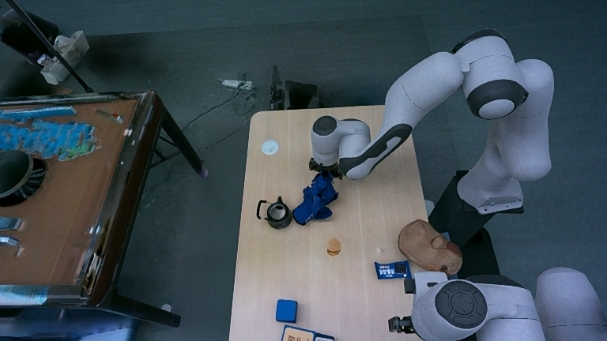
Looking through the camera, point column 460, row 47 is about 0.79 m away.
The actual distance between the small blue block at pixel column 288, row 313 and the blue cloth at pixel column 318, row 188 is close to 0.42 m.
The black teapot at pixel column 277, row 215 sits 1.29 m from the camera.
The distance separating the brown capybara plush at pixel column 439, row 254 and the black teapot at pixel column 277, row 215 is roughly 0.58 m.
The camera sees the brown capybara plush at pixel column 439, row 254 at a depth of 1.08 m.
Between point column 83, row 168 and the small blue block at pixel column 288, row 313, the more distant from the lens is point column 83, row 168.
